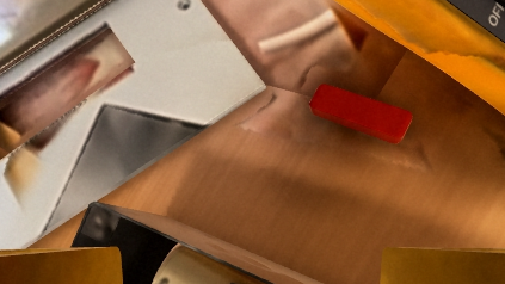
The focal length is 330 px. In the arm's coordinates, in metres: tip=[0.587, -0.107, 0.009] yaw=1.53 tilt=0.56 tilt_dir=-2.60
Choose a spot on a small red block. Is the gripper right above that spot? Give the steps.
Small red block: pixel (381, 125)
Going straight down, the gripper lands at: (303, 263)
Error right in the image ≈ 0.047 m
Error up in the image ≈ 0.070 m
Image right, in the arm's axes = (cos(yaw), sin(yaw)) = (cos(1.53), sin(1.53)) = (0.041, 0.999)
Image up, in the arm's axes = (-sin(yaw), cos(yaw)) = (-0.999, 0.041)
Move = error right × image right + error up × image up = 0.047 × (0.041, 0.999) + 0.070 × (-0.999, 0.041) = (-0.068, 0.050) m
Target = tip + move = (0.587, -0.107) + (-0.068, 0.050) = (0.519, -0.057) m
Length of the move = √((-0.068)² + 0.050²) = 0.084 m
Lined up (within 0.02 m)? 0.084 ≥ 0.02, so no
